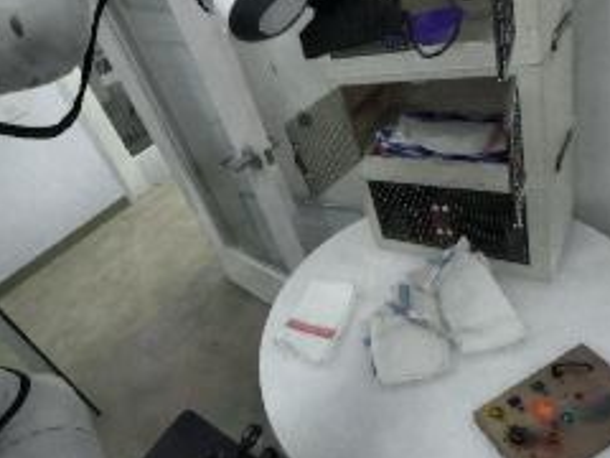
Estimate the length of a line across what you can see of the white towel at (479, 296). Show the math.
Real span ≈ 13.4 cm
Edges: (447, 318), (498, 284)
Apparent span = sqrt((498 - 447)^2 + (318 - 284)^2) = 61 px
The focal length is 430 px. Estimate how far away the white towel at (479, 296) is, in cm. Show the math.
Depth = focal length * real span / apparent span = 430 * 13.4 / 61 = 94.5 cm
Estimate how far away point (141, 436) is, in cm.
184.7
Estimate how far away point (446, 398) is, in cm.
85.3
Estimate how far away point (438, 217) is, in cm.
105.8
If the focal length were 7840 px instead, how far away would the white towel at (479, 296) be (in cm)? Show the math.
Depth = focal length * real span / apparent span = 7840 * 13.4 / 61 = 1722.2 cm
